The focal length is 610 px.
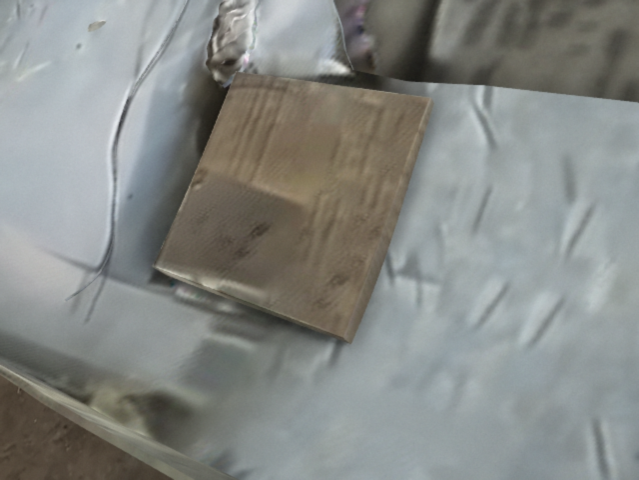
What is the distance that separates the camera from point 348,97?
0.940ft

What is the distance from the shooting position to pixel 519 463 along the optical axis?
19.1cm

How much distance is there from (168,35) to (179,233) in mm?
155

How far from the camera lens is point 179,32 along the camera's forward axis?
0.380m

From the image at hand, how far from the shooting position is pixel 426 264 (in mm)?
243

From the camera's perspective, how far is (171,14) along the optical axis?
15.33 inches

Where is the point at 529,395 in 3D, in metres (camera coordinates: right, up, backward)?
(0.071, -0.052, -0.204)

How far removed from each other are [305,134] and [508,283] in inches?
4.71

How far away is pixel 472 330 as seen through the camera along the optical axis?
0.732 ft

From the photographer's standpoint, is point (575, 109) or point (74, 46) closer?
point (575, 109)

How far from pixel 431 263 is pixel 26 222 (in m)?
0.238

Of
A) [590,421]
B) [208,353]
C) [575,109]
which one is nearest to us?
[590,421]

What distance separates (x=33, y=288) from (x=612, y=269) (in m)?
0.277

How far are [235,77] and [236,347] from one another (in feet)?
0.499

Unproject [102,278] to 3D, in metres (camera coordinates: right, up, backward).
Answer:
(-0.113, -0.020, -0.316)

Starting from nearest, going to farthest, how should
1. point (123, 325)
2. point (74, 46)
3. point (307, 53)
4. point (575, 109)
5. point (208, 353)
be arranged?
point (575, 109) < point (208, 353) < point (123, 325) < point (307, 53) < point (74, 46)

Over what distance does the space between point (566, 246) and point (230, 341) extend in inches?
5.54

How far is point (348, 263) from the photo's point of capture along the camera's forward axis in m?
0.247

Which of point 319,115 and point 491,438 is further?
point 319,115

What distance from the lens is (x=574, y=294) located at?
213 millimetres

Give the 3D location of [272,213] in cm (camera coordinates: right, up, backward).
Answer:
(-2.2, 1.2, -27.6)

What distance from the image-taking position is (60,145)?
372mm
